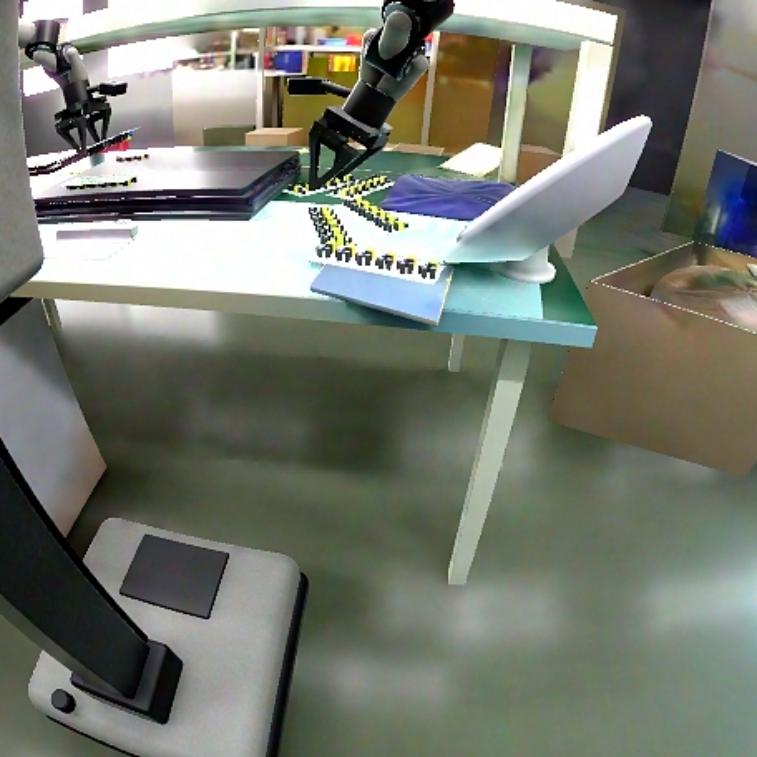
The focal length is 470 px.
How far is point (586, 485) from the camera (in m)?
1.339
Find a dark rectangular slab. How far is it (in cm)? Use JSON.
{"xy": [269, 191], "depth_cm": 82.4}
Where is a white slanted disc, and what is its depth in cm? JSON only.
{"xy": [565, 191], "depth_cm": 47.3}
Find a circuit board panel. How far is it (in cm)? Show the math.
Position in the image: (341, 256)
Edges: (315, 249), (441, 273)
Size in pixels = √((441 - 315)² + (273 - 249)²) = 128 px
Real size ≈ 17.5 cm
Distance = focal length × real size / size in pixels = 470 × 17.5 / 128 = 64.3 cm
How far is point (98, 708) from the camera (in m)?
0.484
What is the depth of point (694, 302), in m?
1.391
